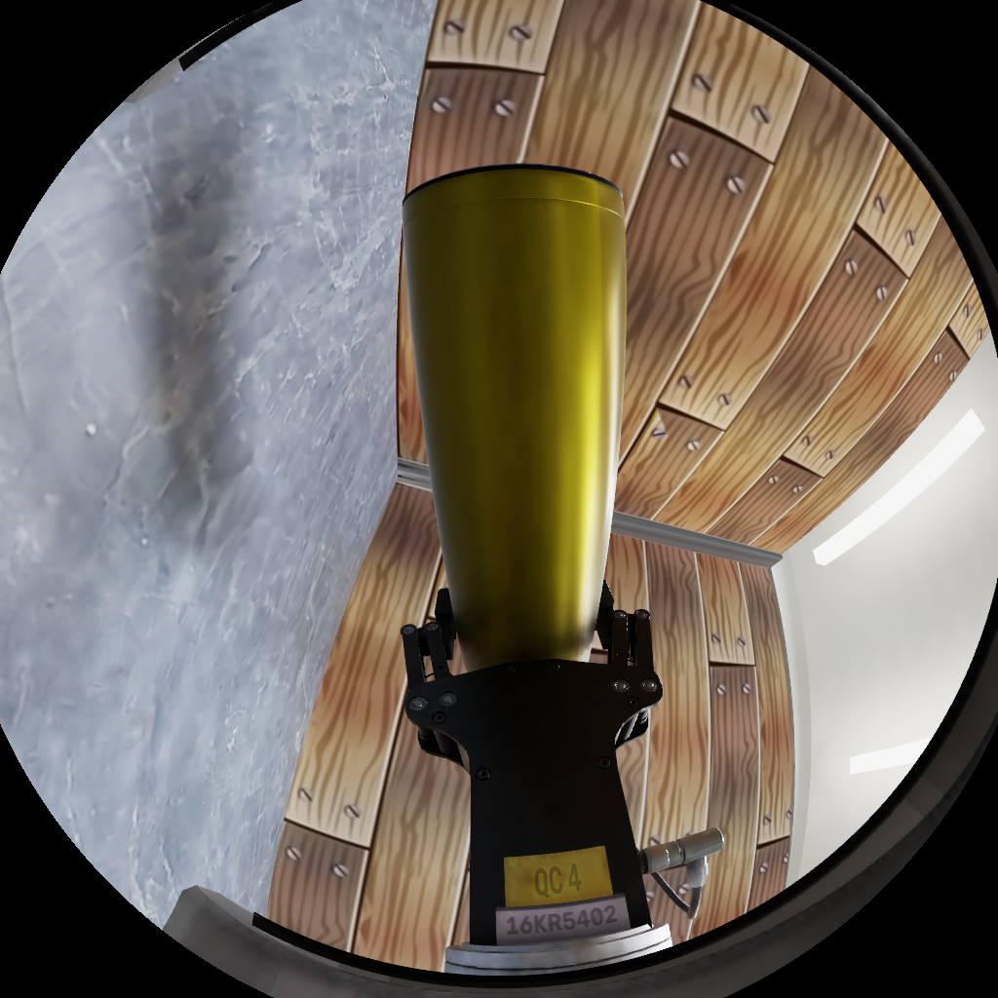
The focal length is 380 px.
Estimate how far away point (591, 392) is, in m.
0.09
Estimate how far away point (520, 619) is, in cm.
12.5
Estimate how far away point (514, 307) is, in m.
0.08
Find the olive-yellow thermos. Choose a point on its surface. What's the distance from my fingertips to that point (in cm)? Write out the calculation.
Where the fingertips would meet: pixel (523, 601), depth ~ 17.9 cm
Olive-yellow thermos: pixel (526, 354), depth ~ 8.2 cm
Ahead = object depth - fingertip depth = 8.2 - 17.9 = -9.7 cm
Right of the fingertips ~ -0.5 cm
Down from the fingertips ~ -8.3 cm
Total distance = sqrt(ahead**2 + right**2 + down**2) = sqrt((-9.7)**2 + (-0.5)**2 + (-8.3)**2) = 12.8 cm
